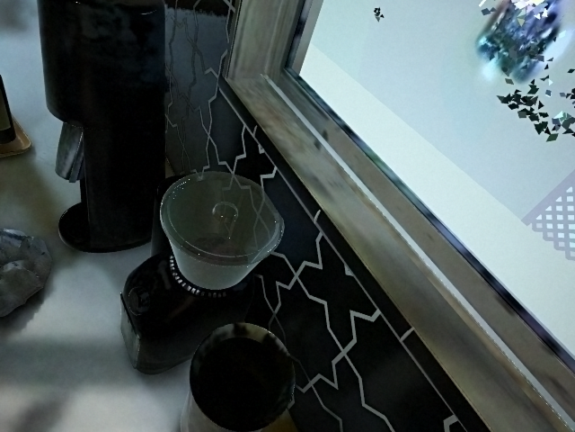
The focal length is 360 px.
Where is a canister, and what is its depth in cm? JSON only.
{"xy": [235, 395], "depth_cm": 55.4}
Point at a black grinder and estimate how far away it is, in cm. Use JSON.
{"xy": [220, 283], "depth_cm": 47.0}
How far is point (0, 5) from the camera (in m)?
1.173
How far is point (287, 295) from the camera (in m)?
0.510
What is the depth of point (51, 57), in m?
0.429
